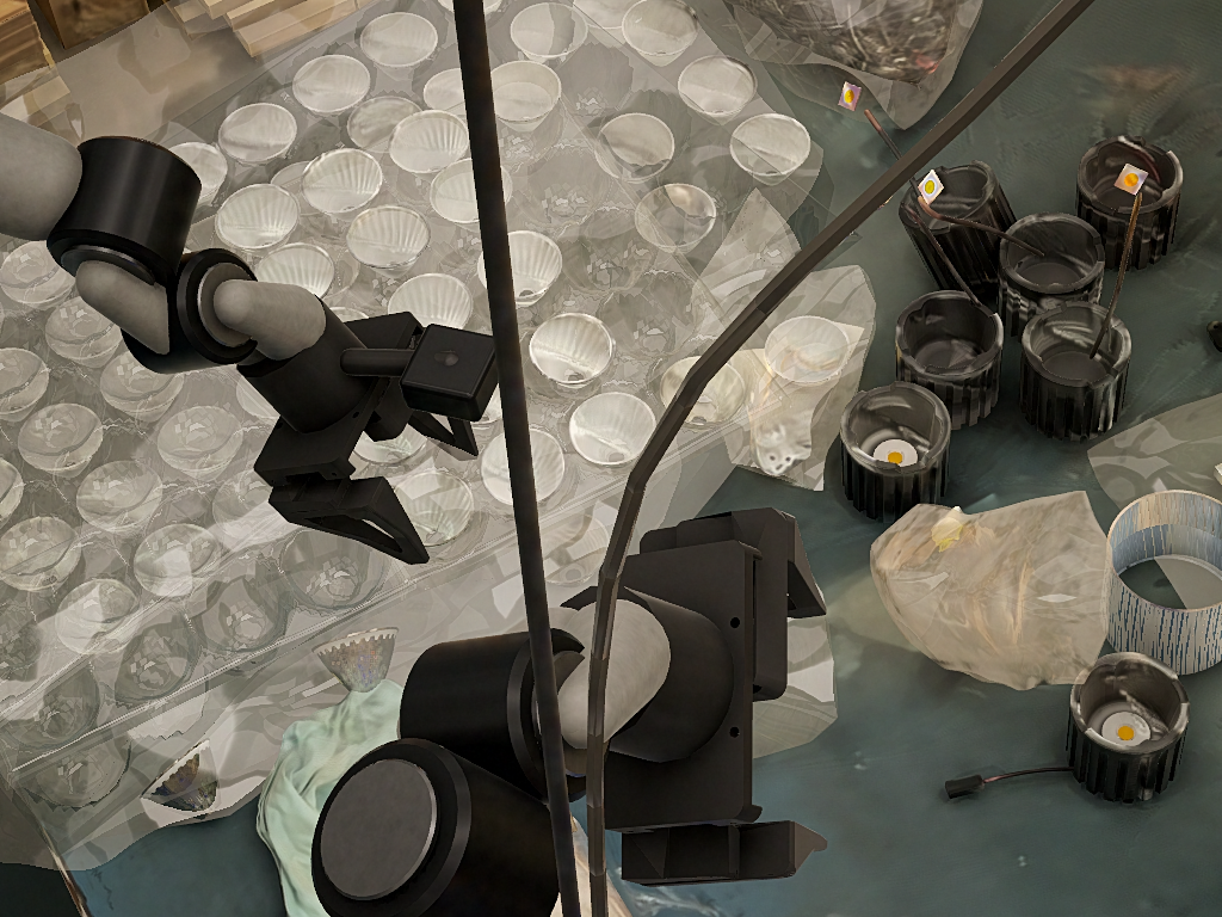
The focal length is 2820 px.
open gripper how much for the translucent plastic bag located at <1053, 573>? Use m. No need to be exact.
approx. 0.1 m

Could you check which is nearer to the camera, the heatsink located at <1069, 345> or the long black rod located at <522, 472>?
the long black rod

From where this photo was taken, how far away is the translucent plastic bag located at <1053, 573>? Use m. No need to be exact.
approx. 1.4 m

